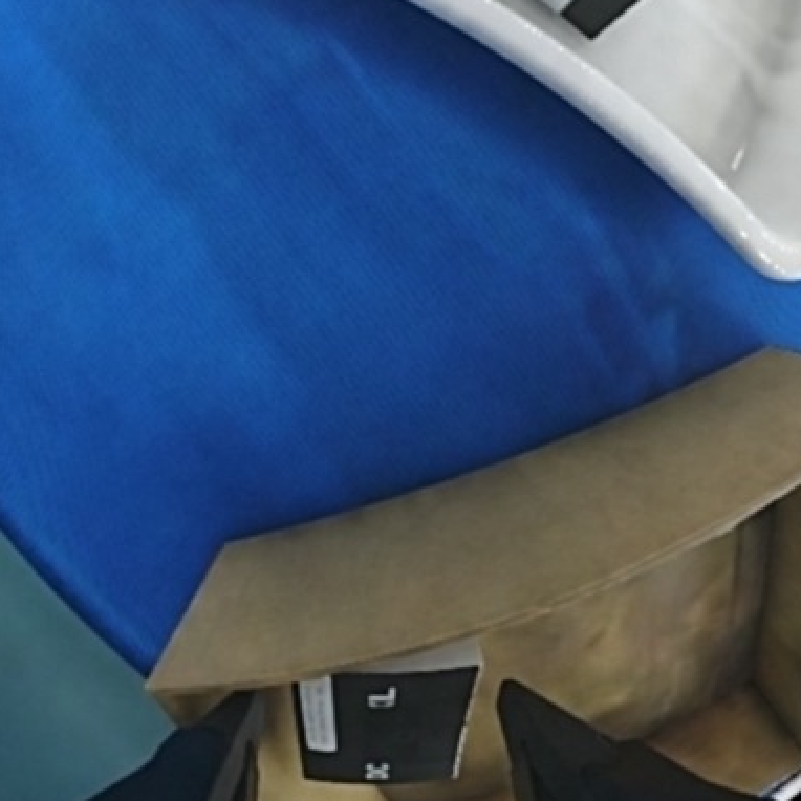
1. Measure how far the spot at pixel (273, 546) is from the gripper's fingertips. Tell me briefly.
Looks like 59 mm.
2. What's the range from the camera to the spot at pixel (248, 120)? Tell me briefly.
I'd say 136 mm.
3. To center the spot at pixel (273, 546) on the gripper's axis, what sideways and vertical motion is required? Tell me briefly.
Go 32 mm to the left and 18 mm up.
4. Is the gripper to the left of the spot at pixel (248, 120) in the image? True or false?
false
